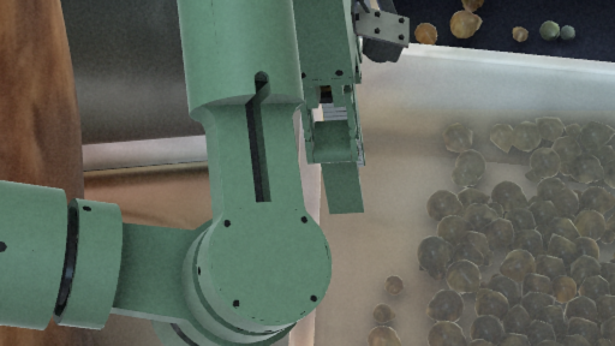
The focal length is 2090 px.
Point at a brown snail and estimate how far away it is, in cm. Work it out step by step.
Position in the image: (469, 24)
Edge pixels: (453, 34), (473, 14)
Size in pixels = √((473 - 453)² + (34 - 14)²) = 28 px
Physical size ≈ 2.5 cm
Depth = focal length × physical size / size in pixels = 2090 × 2.5 / 28 = 186.6 cm
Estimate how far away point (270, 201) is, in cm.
110.4
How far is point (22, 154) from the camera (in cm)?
218.7
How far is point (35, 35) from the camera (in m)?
2.18
